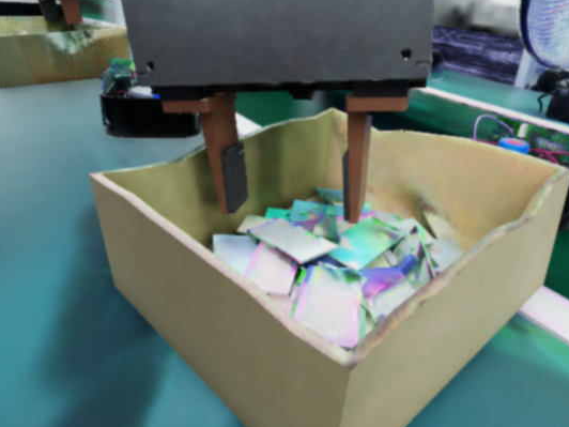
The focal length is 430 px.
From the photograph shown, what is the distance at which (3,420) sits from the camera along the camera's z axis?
7.23 inches

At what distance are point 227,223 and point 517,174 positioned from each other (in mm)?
196

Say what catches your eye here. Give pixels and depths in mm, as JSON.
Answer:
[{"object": "loose board", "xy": [308, 242], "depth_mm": 251}]

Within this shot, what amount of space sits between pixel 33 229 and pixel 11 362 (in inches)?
5.02

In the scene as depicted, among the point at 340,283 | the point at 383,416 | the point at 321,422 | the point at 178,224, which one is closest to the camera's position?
the point at 321,422

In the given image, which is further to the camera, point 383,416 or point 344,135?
point 344,135

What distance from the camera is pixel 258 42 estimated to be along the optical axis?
0.19 meters

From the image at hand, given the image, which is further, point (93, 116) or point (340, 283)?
point (93, 116)

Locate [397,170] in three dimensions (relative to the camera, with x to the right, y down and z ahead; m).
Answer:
(0.088, -0.033, 0.333)

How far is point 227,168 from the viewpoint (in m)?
0.24

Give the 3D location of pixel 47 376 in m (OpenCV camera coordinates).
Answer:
(-0.110, 0.076, 0.204)

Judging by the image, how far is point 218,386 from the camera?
194mm

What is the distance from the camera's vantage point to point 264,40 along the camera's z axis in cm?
19.1

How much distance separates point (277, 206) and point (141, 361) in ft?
0.54

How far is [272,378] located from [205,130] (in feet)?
0.44

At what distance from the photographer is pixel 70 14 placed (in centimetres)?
71.3

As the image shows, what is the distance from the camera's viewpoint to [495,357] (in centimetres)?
23.3

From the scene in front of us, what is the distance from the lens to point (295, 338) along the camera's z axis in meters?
0.13
